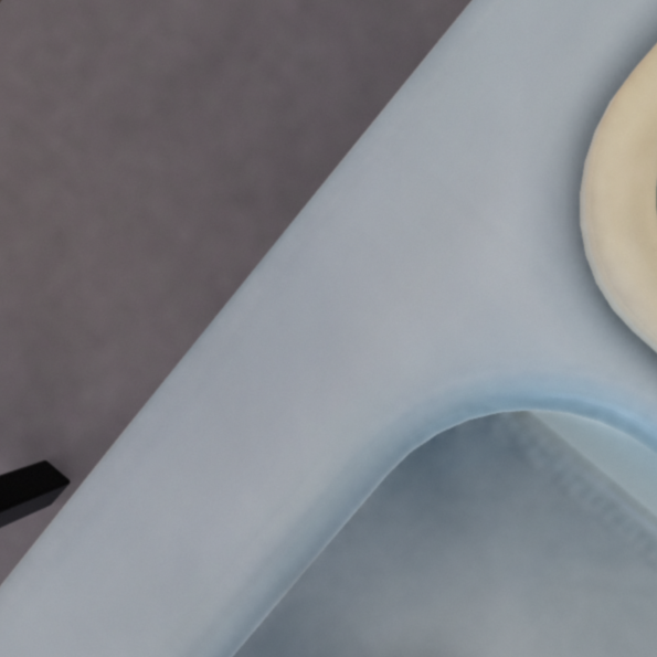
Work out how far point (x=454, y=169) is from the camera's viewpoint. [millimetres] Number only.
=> 107
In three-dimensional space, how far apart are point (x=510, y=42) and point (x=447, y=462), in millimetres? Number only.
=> 82
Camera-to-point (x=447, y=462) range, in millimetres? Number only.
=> 162
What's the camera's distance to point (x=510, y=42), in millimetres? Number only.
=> 106
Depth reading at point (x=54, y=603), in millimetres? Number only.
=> 115
